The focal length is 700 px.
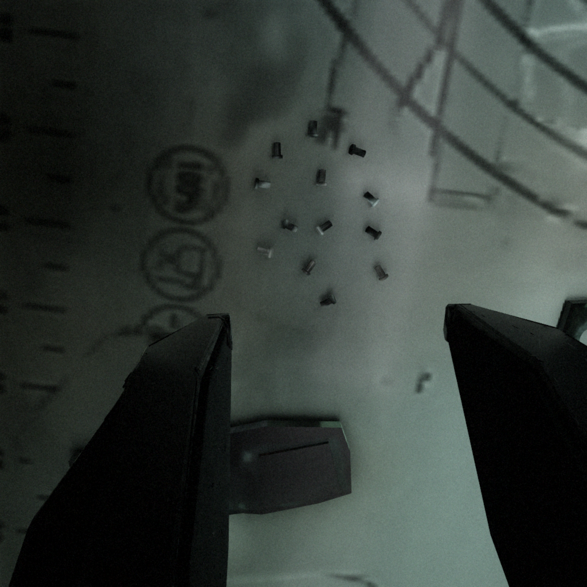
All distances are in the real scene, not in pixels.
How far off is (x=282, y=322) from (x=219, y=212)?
0.03m

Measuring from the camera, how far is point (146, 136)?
0.493 feet

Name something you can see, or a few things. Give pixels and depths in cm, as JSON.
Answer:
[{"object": "dark electronic module", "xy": [298, 456], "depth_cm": 16.6}]

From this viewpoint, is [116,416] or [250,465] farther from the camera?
[250,465]

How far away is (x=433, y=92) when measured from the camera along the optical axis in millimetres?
149

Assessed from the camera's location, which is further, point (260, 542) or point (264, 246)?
point (260, 542)

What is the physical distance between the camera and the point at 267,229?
156 millimetres

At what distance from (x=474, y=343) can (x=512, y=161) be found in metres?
0.08

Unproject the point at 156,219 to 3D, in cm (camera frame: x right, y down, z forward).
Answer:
(-3.1, -1.6, 15.5)

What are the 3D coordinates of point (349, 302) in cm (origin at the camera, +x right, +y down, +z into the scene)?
(1.3, 0.2, 16.2)

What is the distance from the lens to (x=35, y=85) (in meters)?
0.15

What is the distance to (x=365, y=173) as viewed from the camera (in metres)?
0.15

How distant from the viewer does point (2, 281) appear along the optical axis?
158 millimetres

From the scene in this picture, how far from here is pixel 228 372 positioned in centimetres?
9.4

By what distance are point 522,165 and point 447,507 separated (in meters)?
0.09

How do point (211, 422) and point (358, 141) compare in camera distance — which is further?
point (358, 141)

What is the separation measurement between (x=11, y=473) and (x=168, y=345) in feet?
0.36

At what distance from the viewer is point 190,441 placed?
2.48 inches
